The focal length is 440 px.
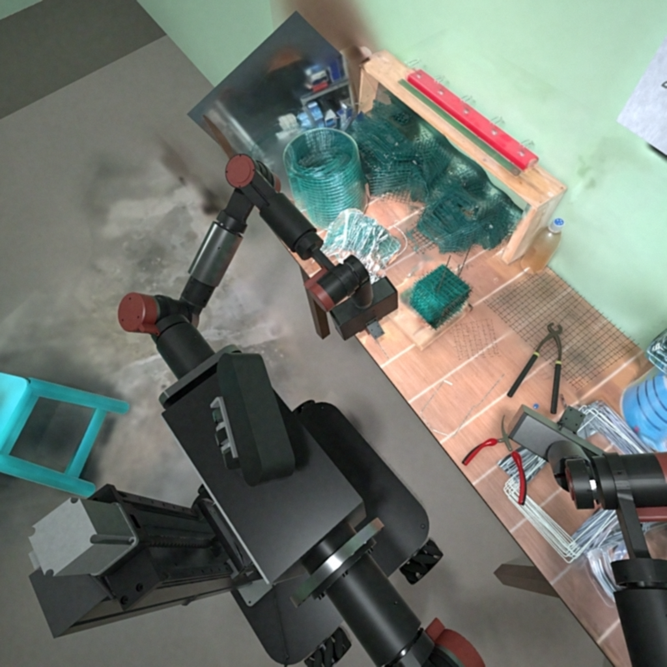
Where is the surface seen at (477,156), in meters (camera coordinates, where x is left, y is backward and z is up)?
(-0.354, -1.084, 0.437)

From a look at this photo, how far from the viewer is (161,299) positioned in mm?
844

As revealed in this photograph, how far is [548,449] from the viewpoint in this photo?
1.978 feet

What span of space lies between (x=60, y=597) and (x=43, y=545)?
0.142 m

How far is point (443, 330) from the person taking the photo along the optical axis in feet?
3.639

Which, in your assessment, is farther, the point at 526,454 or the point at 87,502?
the point at 526,454

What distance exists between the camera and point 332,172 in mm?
1228

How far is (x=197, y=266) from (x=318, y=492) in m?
0.498

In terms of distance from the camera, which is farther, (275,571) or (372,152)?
(372,152)

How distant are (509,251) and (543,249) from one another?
9.2cm

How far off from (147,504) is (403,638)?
1.298ft

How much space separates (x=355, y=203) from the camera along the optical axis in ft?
4.037

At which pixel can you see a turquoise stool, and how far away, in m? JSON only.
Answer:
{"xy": [11, 413], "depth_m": 1.416}

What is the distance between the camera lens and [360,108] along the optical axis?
145.5 centimetres

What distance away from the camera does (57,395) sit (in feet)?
5.141

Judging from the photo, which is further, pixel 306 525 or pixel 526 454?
pixel 526 454

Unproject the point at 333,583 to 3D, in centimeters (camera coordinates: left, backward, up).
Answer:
(0.0, -60.5, -34.3)

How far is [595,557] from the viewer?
0.864 m
